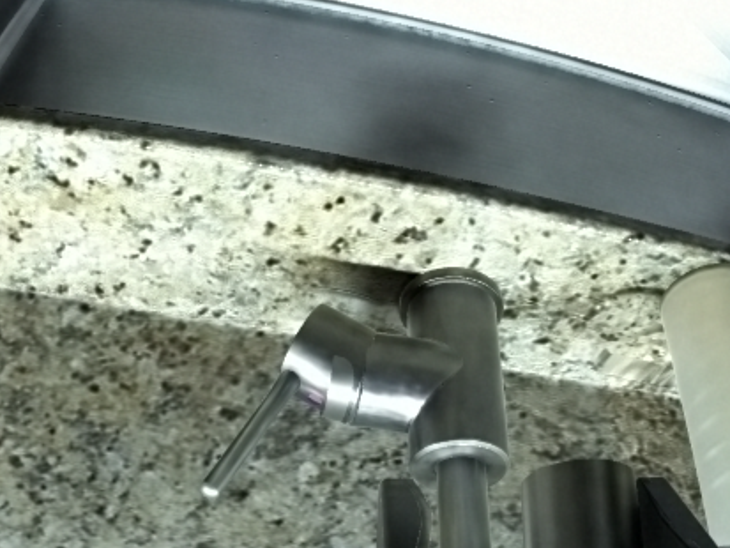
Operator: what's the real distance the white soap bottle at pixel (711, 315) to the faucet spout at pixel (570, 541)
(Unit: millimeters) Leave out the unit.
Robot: 300
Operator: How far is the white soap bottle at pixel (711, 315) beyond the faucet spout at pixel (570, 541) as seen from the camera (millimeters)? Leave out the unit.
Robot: 262
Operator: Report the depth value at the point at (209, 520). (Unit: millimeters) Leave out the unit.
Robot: 385
